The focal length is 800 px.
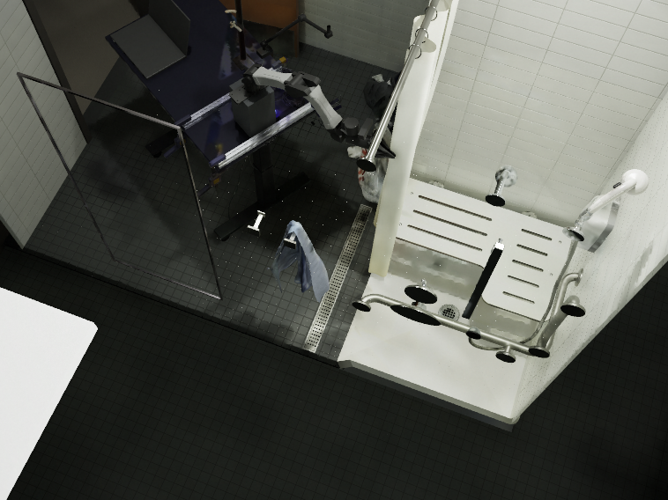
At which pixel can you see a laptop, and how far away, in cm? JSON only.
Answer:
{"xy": [157, 54], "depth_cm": 386.8}

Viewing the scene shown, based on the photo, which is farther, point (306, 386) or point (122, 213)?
point (122, 213)

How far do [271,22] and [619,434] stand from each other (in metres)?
3.036

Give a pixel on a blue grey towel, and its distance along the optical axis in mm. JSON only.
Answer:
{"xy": [306, 279], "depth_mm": 3674}

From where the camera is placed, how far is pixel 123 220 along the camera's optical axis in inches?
178.97

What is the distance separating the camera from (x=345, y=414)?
410.0cm

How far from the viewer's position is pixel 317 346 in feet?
13.955

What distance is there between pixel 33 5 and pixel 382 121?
2138mm

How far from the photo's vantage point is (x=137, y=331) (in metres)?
4.262

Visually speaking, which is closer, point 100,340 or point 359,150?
point 100,340

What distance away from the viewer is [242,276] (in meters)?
4.415

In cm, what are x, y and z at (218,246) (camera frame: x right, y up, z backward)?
(-64.8, 2.2, -449.3)

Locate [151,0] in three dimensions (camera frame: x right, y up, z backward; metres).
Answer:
(-0.886, 1.210, -3.893)

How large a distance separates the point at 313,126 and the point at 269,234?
0.775 m

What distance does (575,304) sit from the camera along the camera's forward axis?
8.963ft

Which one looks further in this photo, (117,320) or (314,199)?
(314,199)

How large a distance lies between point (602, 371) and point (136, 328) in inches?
97.47

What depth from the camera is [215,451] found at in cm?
400.1

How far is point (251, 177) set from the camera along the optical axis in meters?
4.692
